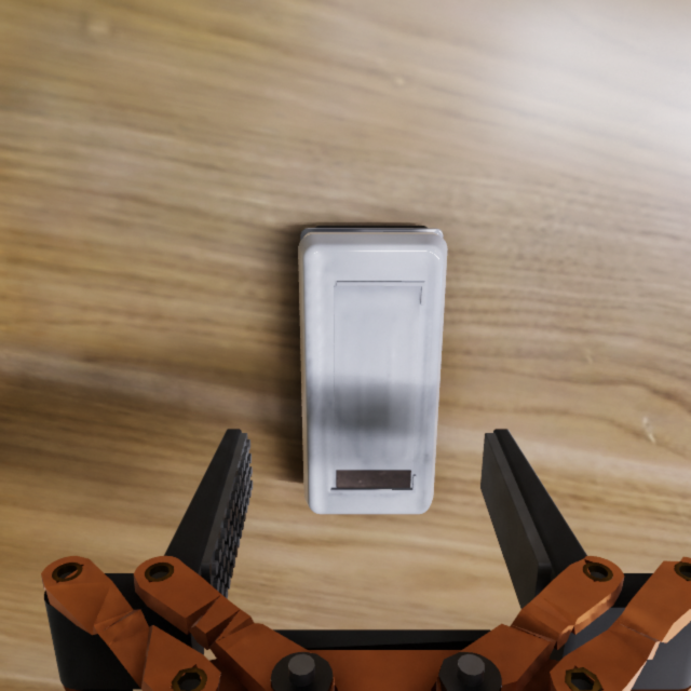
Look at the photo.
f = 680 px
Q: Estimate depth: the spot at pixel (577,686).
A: 0.116 metres
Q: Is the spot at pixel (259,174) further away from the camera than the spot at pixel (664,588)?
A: yes
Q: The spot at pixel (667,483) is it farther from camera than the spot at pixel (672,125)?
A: yes
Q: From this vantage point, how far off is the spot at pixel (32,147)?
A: 0.245 metres
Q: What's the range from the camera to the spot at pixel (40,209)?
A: 0.254 metres
